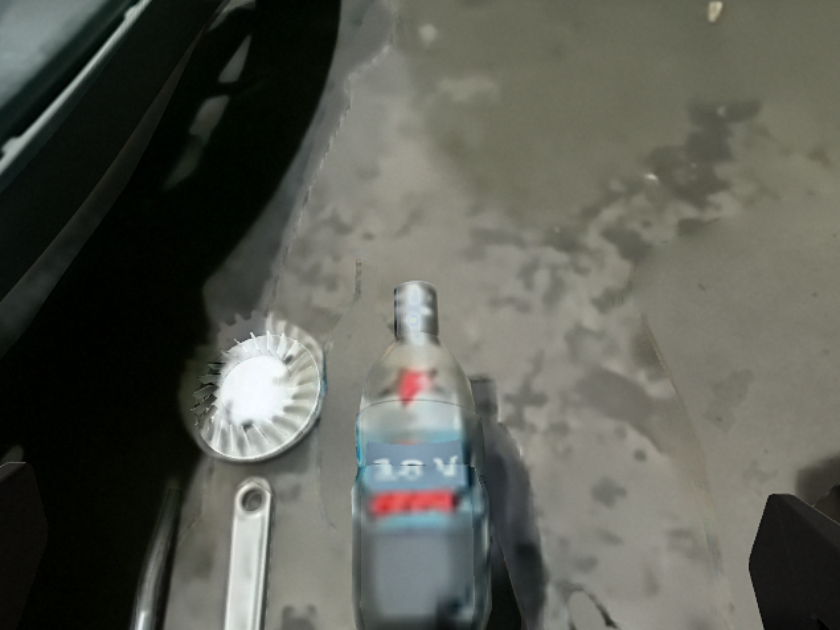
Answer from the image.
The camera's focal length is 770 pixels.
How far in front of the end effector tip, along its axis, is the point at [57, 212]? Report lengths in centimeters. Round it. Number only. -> 30
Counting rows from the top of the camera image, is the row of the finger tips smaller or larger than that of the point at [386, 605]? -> smaller
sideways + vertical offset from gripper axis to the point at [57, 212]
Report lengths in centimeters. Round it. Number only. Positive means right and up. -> -20, -9
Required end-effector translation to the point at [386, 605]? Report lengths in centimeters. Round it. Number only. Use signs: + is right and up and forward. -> -1, -21, 15
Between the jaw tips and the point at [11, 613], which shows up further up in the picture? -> the jaw tips
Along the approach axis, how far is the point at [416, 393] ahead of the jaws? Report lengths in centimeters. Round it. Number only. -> 23
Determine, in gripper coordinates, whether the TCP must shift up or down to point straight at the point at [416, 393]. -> down
